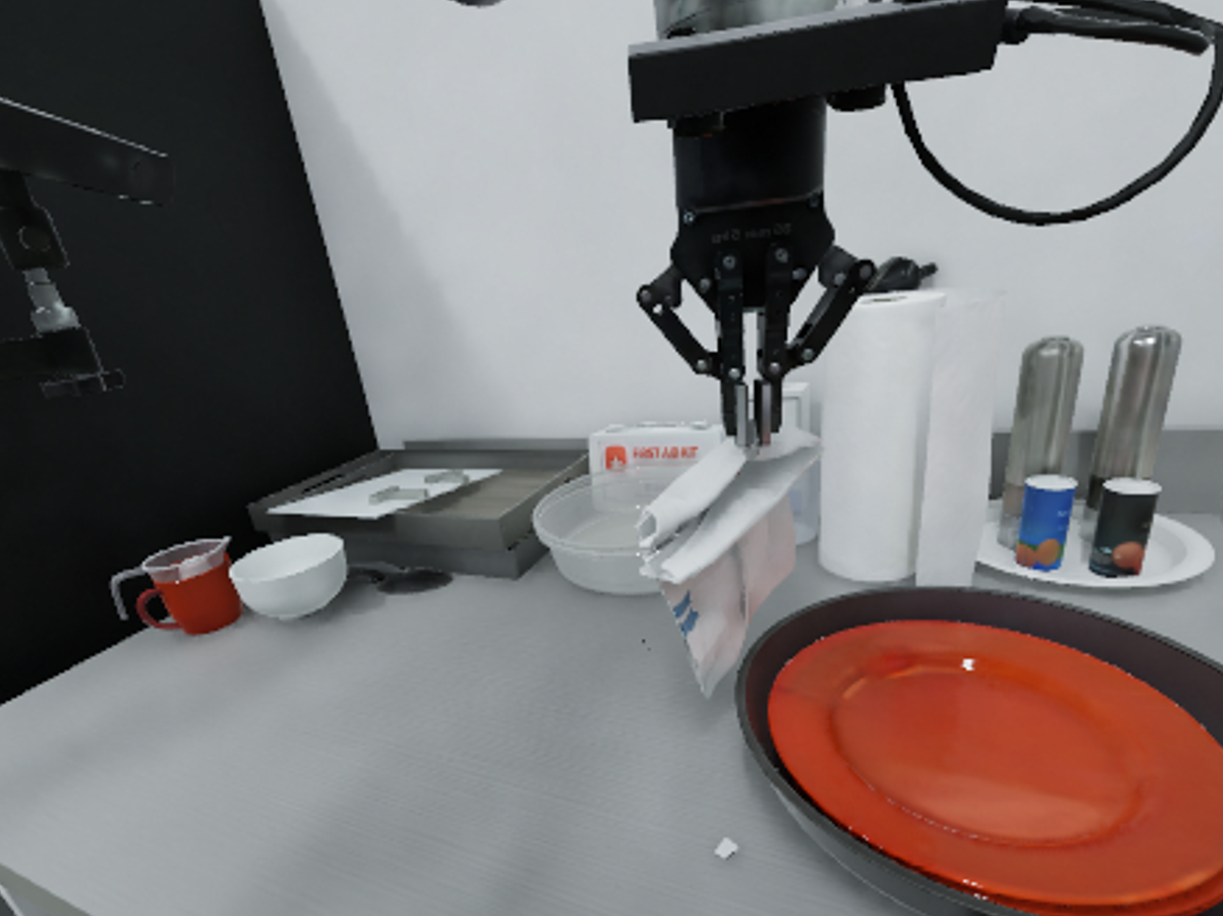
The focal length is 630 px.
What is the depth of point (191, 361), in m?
0.890
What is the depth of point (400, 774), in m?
0.491
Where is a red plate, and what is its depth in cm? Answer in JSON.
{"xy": [961, 749], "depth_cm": 41.3}
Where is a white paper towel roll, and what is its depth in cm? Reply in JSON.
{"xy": [894, 425], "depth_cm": 59.6}
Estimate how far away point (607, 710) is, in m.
0.530
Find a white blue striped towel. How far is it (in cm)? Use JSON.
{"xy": [710, 534], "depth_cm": 38.9}
